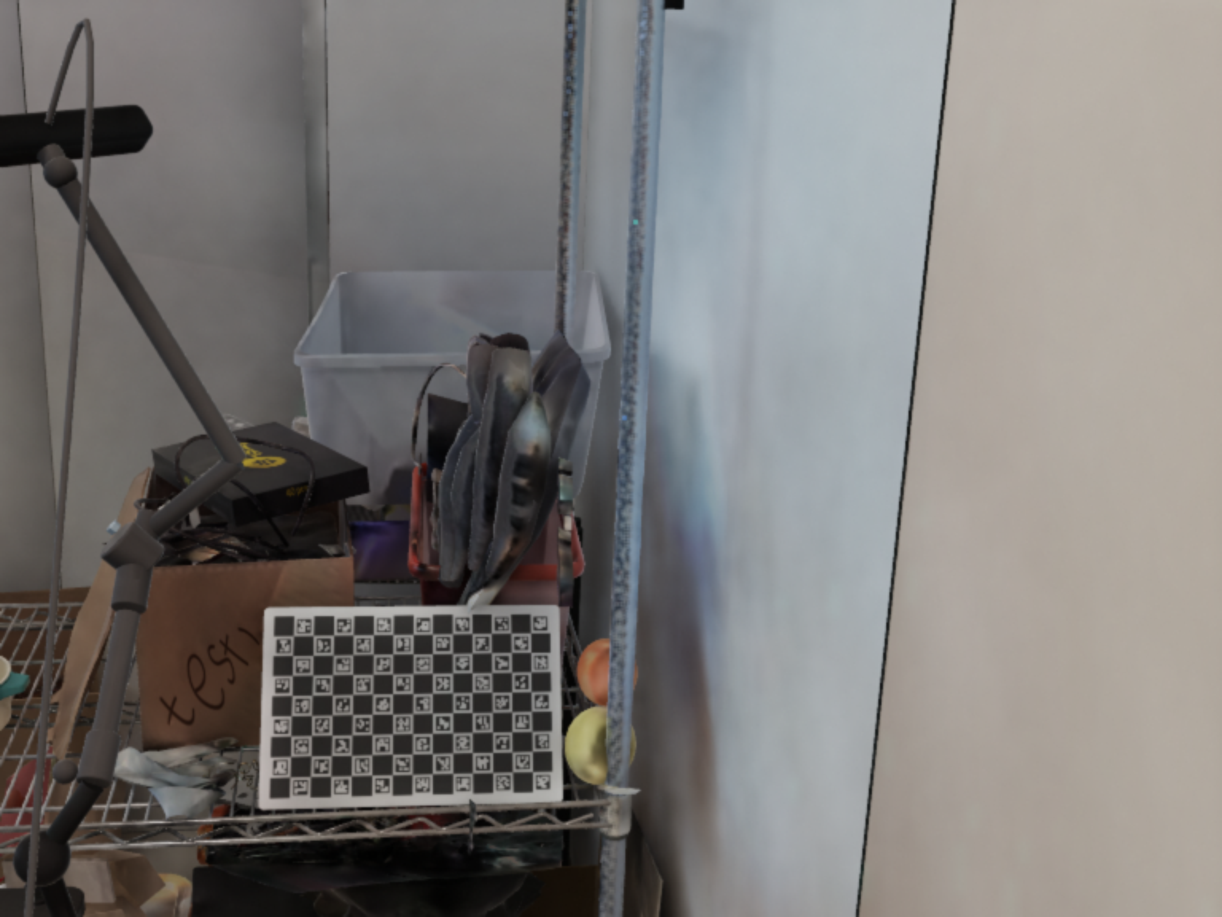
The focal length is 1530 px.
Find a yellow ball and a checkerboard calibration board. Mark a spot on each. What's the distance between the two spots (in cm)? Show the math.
Yellow ball: at (594, 725), depth ≈ 153.4 cm
Checkerboard calibration board: at (495, 678), depth ≈ 155.5 cm
Offset in the image plane ≈ 11.0 cm
Depth offset = 155.5 − 153.4 = 2.1 cm
Straight-line distance = √(offset in the image plane² + depth offset²) = √(11.0² + 2.1²) = 11.2 cm
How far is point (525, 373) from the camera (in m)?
1.557
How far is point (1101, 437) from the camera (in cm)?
73.4
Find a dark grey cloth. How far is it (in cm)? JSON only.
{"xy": [479, 499], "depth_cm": 153.3}
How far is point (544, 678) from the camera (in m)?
1.561
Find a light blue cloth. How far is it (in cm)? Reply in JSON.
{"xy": [194, 784], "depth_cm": 151.3}
